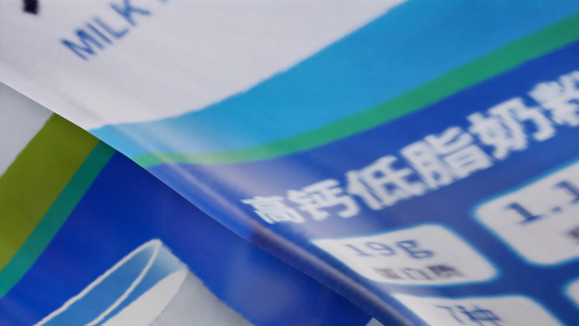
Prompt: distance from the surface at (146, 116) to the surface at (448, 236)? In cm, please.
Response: 7.5

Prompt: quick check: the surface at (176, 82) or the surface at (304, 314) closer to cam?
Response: surface at (176, 82)

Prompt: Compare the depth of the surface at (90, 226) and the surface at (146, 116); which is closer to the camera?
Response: surface at (146, 116)

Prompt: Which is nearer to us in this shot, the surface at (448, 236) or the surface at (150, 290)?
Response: surface at (448, 236)

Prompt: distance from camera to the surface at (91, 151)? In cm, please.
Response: 29.8

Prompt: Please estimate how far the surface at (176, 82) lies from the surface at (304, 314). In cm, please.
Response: 12.8

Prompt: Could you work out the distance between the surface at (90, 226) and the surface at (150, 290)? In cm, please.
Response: 2.7

